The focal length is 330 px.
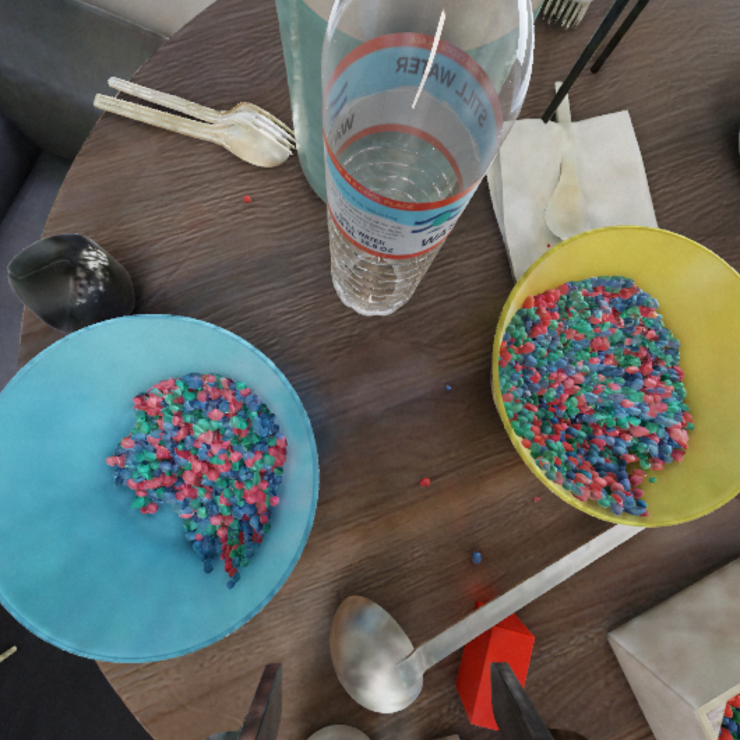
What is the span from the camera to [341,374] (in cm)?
24.5

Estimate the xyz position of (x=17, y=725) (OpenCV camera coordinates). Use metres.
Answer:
(-1.209, 1.222, 1.010)

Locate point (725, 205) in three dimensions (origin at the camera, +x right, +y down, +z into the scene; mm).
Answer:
(299, -136, 295)

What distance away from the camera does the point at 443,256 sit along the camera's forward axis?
26.6cm

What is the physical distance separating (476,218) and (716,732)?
1.148ft

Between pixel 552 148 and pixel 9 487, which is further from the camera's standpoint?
pixel 552 148

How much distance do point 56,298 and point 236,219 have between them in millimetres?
127

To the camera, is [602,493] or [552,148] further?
[552,148]

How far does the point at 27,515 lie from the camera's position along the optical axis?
0.169 m

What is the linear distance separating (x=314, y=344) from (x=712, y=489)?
0.263 m

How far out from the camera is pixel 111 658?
0.484 ft

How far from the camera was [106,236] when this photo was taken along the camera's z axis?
0.243 meters

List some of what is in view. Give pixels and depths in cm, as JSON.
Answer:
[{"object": "blue bowl", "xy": [52, 487], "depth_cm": 18.3}, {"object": "long beige utensil", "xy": [235, 136], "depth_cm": 25.4}, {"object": "yellow bowl", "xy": [732, 316], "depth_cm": 21.5}, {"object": "pebbles", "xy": [217, 402], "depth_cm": 21.1}]

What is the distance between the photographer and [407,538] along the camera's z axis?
0.233m

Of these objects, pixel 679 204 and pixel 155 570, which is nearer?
pixel 155 570

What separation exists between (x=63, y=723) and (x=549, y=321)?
1897 millimetres

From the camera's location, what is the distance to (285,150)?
0.256 metres

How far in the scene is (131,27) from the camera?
2.538 ft
